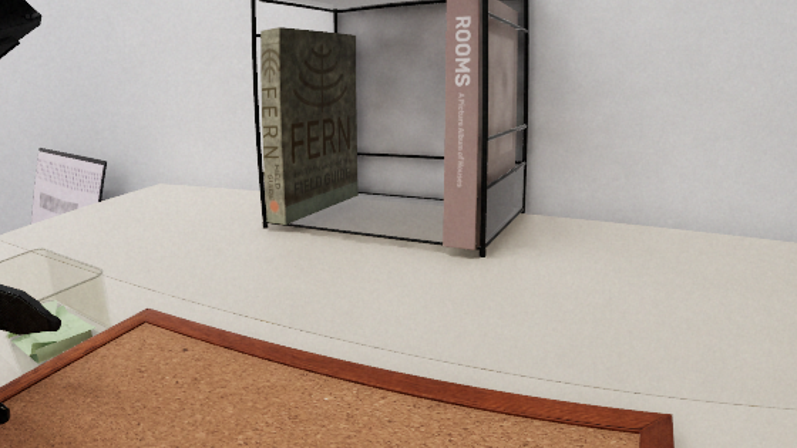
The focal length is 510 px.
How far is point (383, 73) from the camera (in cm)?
74.0
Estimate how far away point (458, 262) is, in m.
0.53
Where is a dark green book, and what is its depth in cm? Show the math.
Location: (318, 114)
Edge pixels: (307, 29), (311, 214)
Size in pixels = sqrt((311 - 307)^2 + (214 - 29)^2) = 185 px
Actual size ≈ 24.8 cm
Distance = focal length * actual size / size in pixels = 510 * 24.8 / 185 = 68.4 cm
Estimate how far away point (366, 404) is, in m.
0.27
